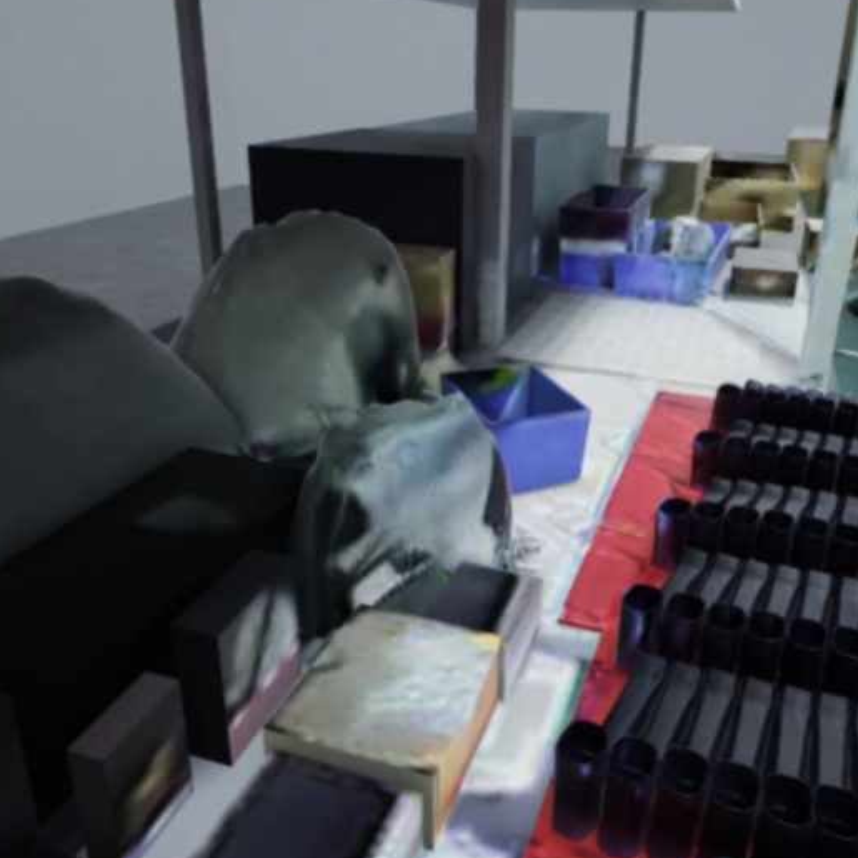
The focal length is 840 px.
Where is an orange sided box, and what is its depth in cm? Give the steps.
Location: (415, 695)
Edges: (306, 672), (479, 749)
Span in the image = √((479 - 306)² + (749 - 672)²) = 189 px
True span ≈ 11.3 cm
Depth = focal length · true span / span in the image = 840 · 11.3 / 189 = 50.2 cm
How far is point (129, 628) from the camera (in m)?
0.509
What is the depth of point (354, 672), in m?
0.499
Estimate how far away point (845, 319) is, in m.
1.412
